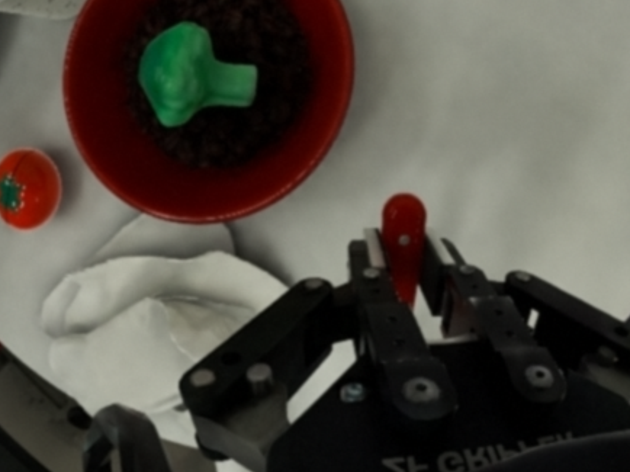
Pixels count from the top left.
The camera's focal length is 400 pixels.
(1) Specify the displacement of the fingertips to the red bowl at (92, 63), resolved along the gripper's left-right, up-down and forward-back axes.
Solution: 168 millimeters to the left, 86 millimeters up, 64 millimeters forward
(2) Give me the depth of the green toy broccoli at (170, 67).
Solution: ~165 millimeters
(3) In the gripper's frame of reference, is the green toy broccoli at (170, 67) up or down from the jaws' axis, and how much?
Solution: 77 millimeters up
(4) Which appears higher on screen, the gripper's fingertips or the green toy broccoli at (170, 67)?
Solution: the green toy broccoli at (170, 67)
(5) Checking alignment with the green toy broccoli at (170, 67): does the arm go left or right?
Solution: left
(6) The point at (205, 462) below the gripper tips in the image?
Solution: yes
